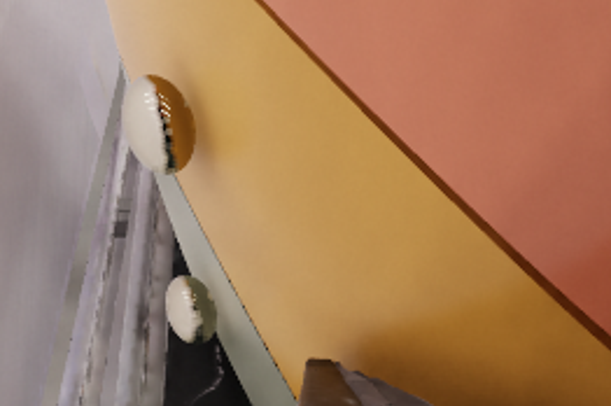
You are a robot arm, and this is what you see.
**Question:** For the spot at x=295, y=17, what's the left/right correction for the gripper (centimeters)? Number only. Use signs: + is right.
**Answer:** -0.8

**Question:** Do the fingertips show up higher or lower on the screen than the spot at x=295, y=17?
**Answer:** lower

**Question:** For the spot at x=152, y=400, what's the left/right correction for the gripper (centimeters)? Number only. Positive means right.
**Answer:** -5.5

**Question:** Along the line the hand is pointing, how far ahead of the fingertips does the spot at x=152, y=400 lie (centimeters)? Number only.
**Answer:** 9.8

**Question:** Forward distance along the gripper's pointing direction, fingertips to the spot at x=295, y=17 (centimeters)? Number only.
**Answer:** 1.4

